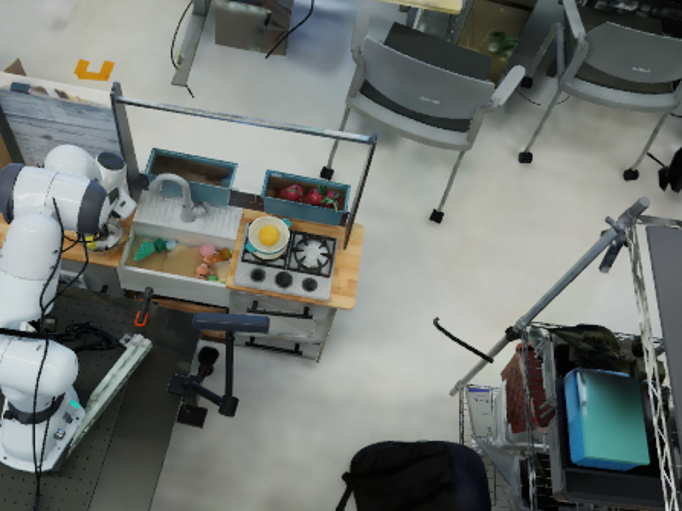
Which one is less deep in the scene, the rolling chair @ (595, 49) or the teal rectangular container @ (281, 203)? The teal rectangular container
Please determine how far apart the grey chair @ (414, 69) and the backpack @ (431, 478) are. Roughly 1.34 m
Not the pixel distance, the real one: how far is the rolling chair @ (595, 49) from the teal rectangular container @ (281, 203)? Roughly 1.46 m
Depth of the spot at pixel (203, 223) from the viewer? Roughly 2.21 m
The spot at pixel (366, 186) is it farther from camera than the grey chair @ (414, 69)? Yes
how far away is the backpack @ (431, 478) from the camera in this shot Roughly 2.22 m
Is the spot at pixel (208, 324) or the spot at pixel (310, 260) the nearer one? The spot at pixel (208, 324)
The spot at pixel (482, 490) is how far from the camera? Roughly 2.23 m
